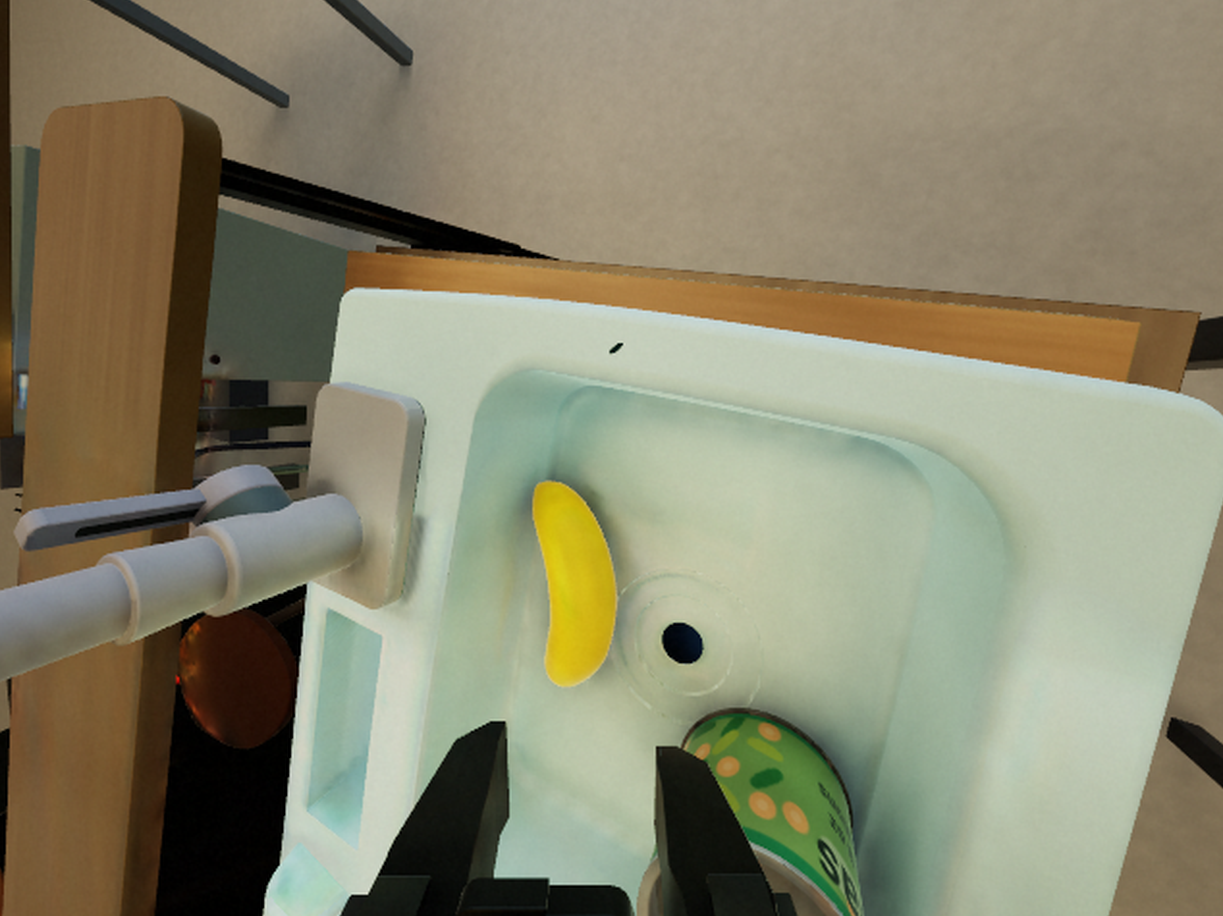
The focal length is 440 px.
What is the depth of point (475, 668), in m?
0.188
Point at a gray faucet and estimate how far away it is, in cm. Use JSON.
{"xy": [145, 587], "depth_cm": 11.1}
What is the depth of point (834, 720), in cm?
16.8
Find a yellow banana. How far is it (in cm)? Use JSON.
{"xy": [570, 627], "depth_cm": 17.5}
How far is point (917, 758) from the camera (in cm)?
13.3
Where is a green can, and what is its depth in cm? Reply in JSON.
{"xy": [789, 770], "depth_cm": 15.2}
